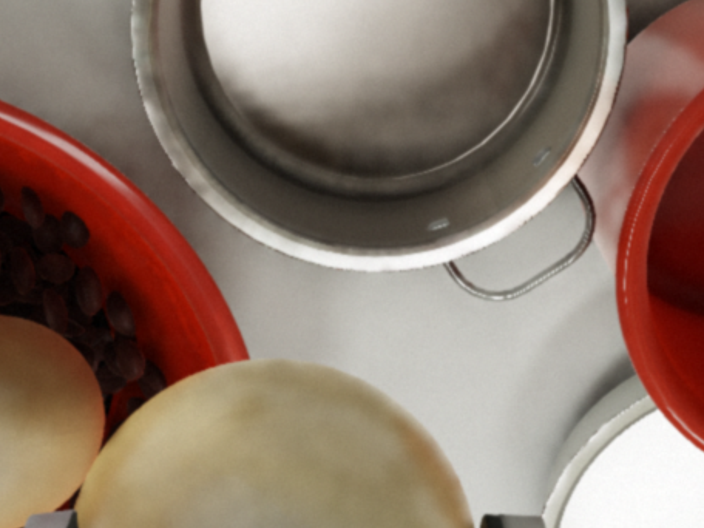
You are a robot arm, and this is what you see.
The z-distance from the camera to the point at (471,156) is thirty-one centimetres.
The distance between the lens and the point at (363,193) is thirty-one centimetres.
Looking at the point at (683,382) and the point at (527,320), the one further back is the point at (527,320).
Between the point at (443,261) and the point at (653,187), the one closer to the camera is the point at (653,187).
The camera is separated from the point at (283,198) by thirty centimetres.
A string stretched from the point at (653,187) to the point at (471,156) would measure eight centimetres.
